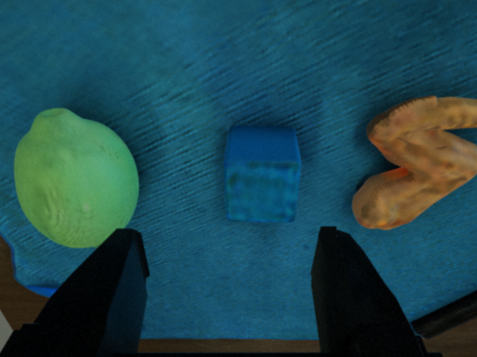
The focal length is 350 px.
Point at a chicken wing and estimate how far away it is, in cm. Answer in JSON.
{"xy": [393, 200], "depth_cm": 15.3}
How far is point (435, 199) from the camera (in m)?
0.153
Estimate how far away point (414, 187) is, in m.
0.150
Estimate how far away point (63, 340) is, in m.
0.073
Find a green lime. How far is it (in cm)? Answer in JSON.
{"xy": [63, 161], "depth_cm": 12.0}
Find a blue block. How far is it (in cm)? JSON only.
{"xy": [274, 191], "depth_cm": 13.4}
